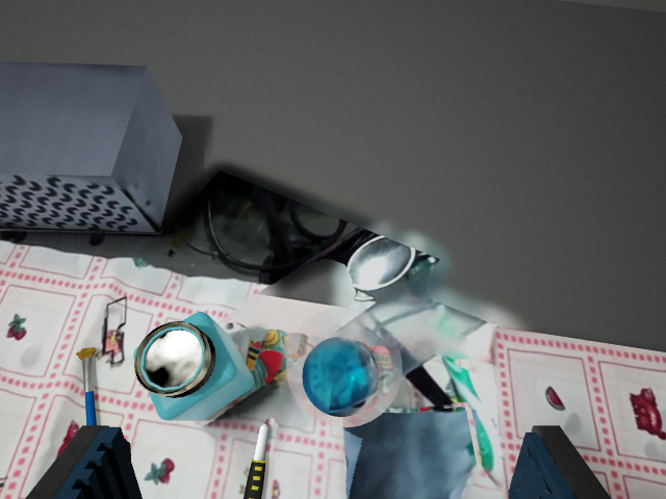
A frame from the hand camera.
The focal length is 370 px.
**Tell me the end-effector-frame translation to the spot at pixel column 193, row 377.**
The hand-frame displacement from the fingertips to the spot at pixel column 193, row 377 is 8.0 centimetres to the left, 7.6 centimetres down and 11.3 centimetres forward.

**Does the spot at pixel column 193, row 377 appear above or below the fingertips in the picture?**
The spot at pixel column 193, row 377 appears above the fingertips in the picture.

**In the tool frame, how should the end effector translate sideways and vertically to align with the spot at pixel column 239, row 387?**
To center the spot at pixel column 239, row 387 on the tool axis, the gripper moves 6.5 centimetres to the left and 11.8 centimetres down.

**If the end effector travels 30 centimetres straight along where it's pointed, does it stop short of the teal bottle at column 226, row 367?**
No

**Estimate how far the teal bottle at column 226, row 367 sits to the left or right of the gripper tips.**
6.6 centimetres to the left, roughly.

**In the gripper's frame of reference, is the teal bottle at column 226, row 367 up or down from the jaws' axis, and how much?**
The gripper should go 8.3 centimetres down.

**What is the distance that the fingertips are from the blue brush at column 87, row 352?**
I estimate 30.3 centimetres.

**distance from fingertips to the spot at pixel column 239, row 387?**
I estimate 20.2 centimetres.

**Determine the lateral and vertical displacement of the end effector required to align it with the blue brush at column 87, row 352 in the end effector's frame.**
It's 20.1 centimetres to the left and 12.1 centimetres down in the gripper's frame.

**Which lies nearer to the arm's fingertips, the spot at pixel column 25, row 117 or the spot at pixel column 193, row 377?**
That's the spot at pixel column 193, row 377.

